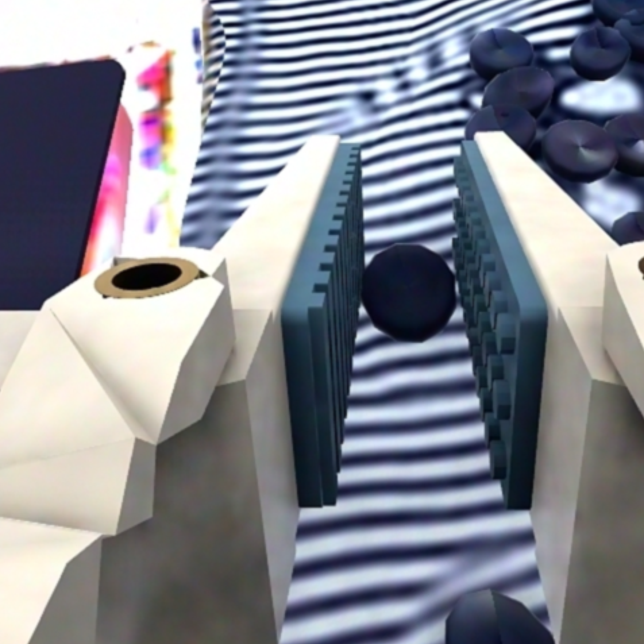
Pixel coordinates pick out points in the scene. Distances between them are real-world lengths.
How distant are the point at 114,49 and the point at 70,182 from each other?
5.7 centimetres

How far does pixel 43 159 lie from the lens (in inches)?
6.04

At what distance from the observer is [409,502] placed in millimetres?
107

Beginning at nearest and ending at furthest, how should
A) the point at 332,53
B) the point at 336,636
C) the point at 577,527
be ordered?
the point at 577,527
the point at 336,636
the point at 332,53

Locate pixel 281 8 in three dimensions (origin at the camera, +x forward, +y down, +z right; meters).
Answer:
(0.176, -0.081, -0.010)

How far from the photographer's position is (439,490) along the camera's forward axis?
0.108 m

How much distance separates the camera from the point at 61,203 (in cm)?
14.7

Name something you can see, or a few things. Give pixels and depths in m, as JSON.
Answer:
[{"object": "black button", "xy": [405, 293], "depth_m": 0.102}]

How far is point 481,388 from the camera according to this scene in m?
0.065

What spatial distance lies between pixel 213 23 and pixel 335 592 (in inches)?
5.85

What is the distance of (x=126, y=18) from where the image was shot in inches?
7.54

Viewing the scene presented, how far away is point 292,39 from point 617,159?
8.6 cm

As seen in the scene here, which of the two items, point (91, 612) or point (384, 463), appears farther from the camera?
point (384, 463)

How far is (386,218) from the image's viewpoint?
0.455 ft

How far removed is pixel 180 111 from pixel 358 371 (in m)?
0.088

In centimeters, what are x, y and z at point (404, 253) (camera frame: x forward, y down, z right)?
(10.4, -1.1, 1.3)

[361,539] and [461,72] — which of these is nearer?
[361,539]

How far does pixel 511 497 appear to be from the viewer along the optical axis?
2.19 inches
